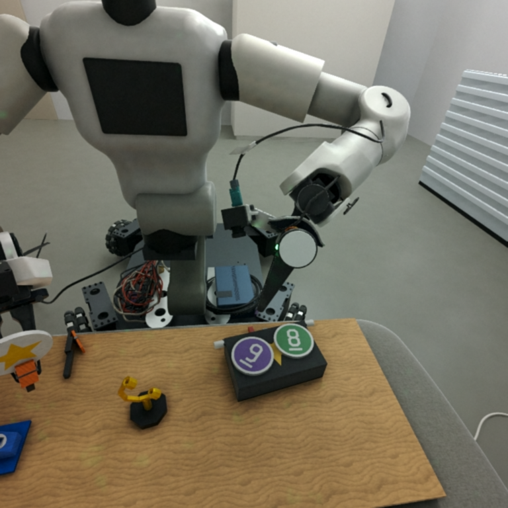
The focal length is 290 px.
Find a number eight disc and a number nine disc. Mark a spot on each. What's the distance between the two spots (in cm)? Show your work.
Number eight disc: pixel (286, 339), depth ~ 44.9 cm
Number nine disc: pixel (252, 351), depth ~ 42.9 cm
Gap in the image plane ~ 5.3 cm
Depth gap = 44.9 - 42.9 = 2.0 cm
Total distance = sqrt(gap in the image plane**2 + depth gap**2) = sqrt(5.3**2 + 2.0**2) = 5.7 cm
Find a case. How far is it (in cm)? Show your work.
Location: (250, 385)
Edges: (262, 328), (280, 389)
Size in the image = sqrt((280 - 262)**2 + (389 - 328)**2) = 64 px
Physical size ~ 9.2 cm
Distance = focal length * physical size / size in the image = 290 * 9.2 / 64 = 41.7 cm
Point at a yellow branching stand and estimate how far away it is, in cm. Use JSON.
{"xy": [141, 411], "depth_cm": 38.3}
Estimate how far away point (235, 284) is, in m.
0.842
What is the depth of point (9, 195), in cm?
158.3
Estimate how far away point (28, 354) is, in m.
0.299
